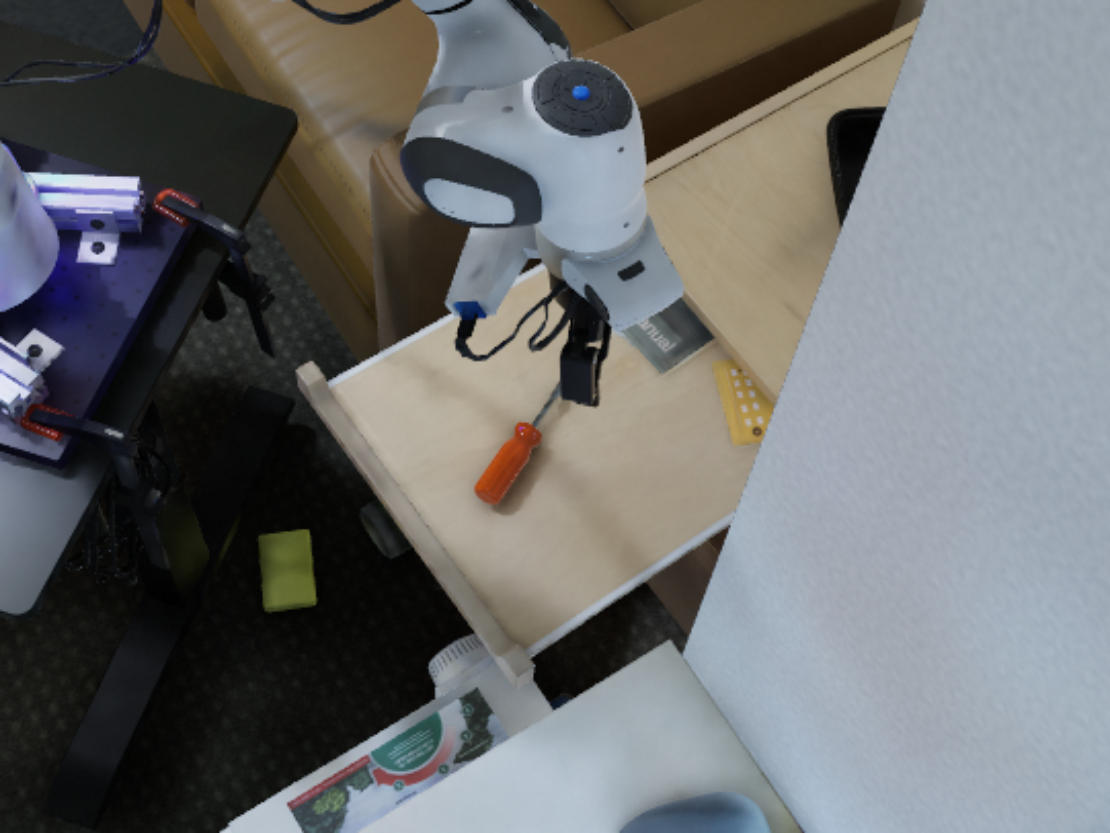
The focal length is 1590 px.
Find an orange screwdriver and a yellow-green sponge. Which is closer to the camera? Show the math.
Orange screwdriver: at (499, 468), depth ≈ 152.1 cm
Yellow-green sponge: at (280, 552), depth ≈ 219.2 cm
Compare the depths: 152.1 < 219.2
Closer: orange screwdriver
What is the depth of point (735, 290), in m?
1.650
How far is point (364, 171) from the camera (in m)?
2.018
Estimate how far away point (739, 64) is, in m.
1.868
